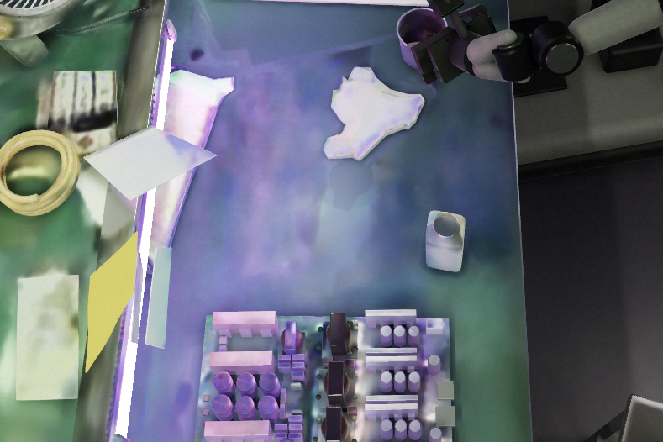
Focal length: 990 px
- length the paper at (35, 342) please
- 0.14 m
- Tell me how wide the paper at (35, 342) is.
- 0.07 m
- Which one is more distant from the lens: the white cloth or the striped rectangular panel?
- The white cloth
